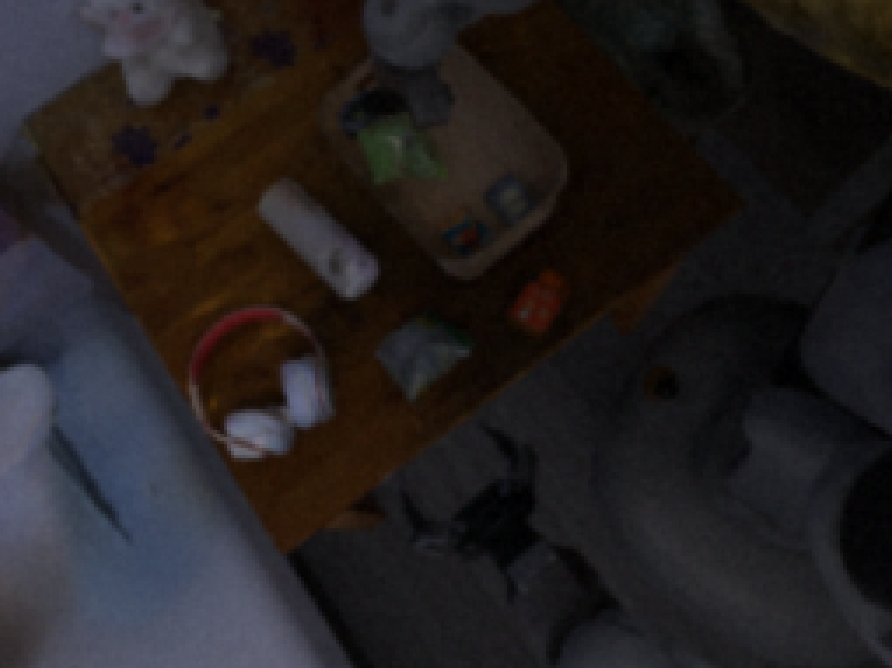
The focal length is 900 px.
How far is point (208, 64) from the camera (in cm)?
128.4
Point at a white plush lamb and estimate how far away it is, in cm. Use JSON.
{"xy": [162, 8], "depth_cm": 121.2}
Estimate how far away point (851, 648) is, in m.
1.40
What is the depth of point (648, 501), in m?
1.50
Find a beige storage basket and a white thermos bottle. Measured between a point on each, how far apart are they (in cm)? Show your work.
Beige storage basket: pixel (491, 127), depth ≈ 122.0 cm
White thermos bottle: pixel (323, 246), depth ≈ 115.8 cm
Offset in the image plane ≈ 27.6 cm
Depth offset = 122.0 − 115.8 = 6.2 cm
Total distance = √(offset in the image plane² + depth offset²) = √(27.6² + 6.2²) = 28.3 cm
